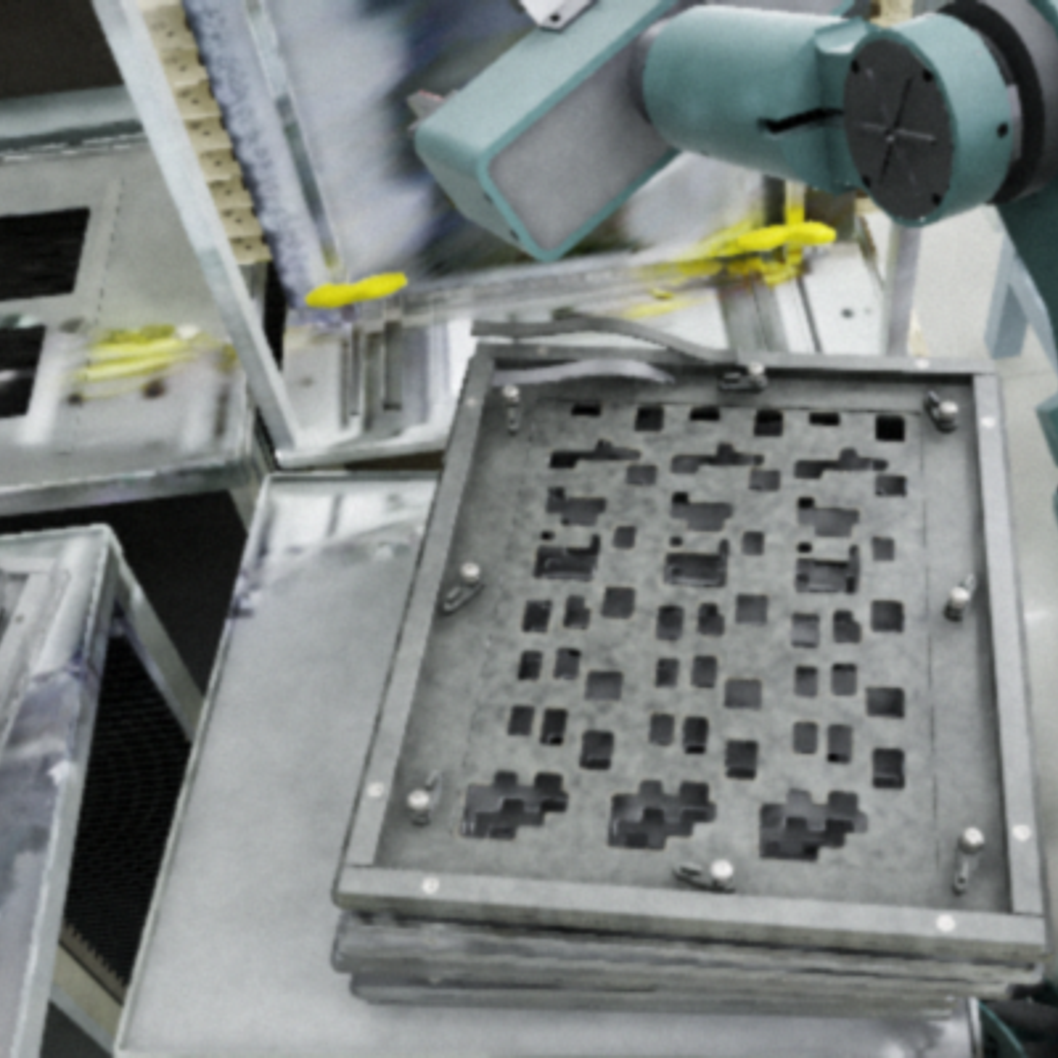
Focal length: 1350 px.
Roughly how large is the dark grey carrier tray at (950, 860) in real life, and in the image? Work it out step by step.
Actual size ~ 23.7 cm
Edges: (404, 607), (1028, 655)
Apparent size = sqrt((1028 - 404)**2 + (655 - 607)**2) = 626 px
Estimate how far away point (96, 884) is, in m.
0.988
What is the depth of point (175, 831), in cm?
61.8
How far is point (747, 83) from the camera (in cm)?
38.2
